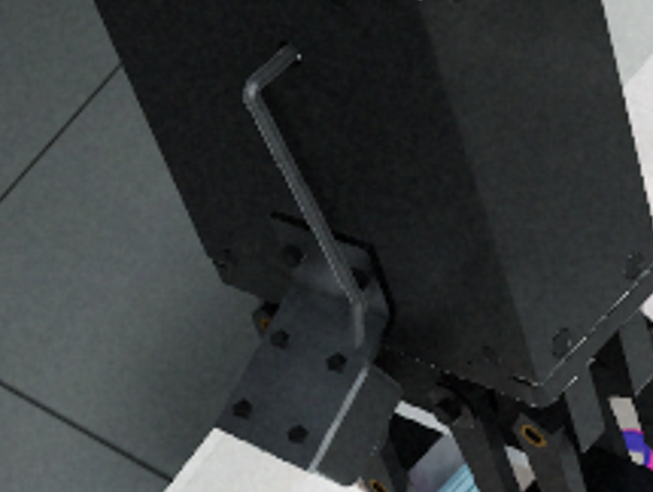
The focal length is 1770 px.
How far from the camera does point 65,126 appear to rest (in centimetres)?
193.7

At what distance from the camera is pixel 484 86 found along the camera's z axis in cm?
29.5

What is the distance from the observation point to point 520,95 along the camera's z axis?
0.993ft

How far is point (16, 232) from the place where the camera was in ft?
6.095

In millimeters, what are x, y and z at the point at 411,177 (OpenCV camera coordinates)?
(15, -12, 312)

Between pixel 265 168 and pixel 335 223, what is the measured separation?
1.8 cm

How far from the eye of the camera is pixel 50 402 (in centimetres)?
170.8

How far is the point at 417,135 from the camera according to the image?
303mm

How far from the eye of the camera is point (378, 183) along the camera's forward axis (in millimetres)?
321

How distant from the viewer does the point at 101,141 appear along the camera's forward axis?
190.8cm

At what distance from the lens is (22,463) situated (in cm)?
167.1

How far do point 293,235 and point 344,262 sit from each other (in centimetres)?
1.9

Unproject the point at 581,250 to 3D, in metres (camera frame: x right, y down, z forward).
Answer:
(0.046, 0.001, 0.327)

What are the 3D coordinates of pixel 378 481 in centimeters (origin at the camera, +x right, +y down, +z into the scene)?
(1.2, 5.5, 41.1)
